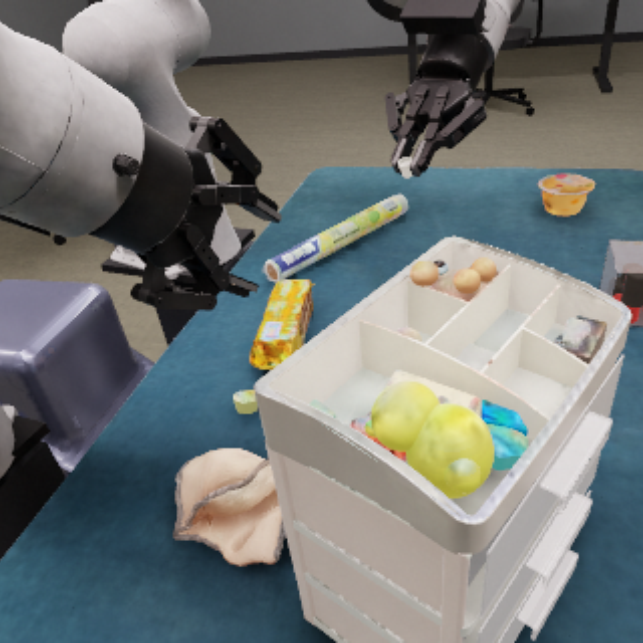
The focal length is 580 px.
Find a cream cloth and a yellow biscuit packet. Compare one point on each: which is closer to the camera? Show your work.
Cream cloth: at (236, 483), depth: about 54.1 cm
Yellow biscuit packet: at (292, 324), depth: about 72.8 cm
Comparison: 54.1 < 72.8
Answer: cream cloth
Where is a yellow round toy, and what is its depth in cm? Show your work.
Location: (416, 424)
Edges: (382, 391), (487, 475)
Apparent span = sqrt((487 - 382)^2 + (475 - 391)^2) = 134 px
True span: about 6.5 cm
Distance from the camera = focal length * true span / apparent span = 580 * 6.5 / 134 = 28.1 cm
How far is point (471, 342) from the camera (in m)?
0.403
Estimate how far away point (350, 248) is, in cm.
97.2
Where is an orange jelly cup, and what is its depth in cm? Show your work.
Location: (561, 195)
Edges: (543, 194), (586, 194)
Apparent span = 586 - 543 = 43 px
True span: about 6.9 cm
Distance from the camera = focal length * true span / apparent span = 580 * 6.9 / 43 = 93.1 cm
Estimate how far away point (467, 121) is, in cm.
66.7
